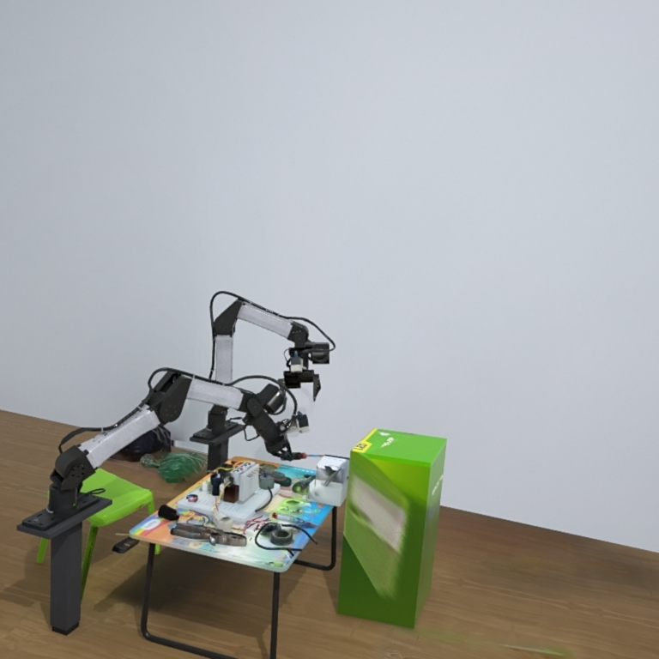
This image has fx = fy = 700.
**Question:** The green plastic bag at [180, 467] vs the spot at pixel [218, 420]: is the first one farther from the camera?
**Answer:** Yes.

**Question:** how about the white carton at [325, 493], is it farther than 4 meters from the camera
**Answer:** No.

**Question:** distance camera the spot at pixel [213, 383]
Use meters.
**Answer:** 1.89 meters.

**Question:** Can you see whether the spot at pixel [84, 515] or the spot at pixel [133, 500] is farther from the camera?
**Answer:** The spot at pixel [133, 500].

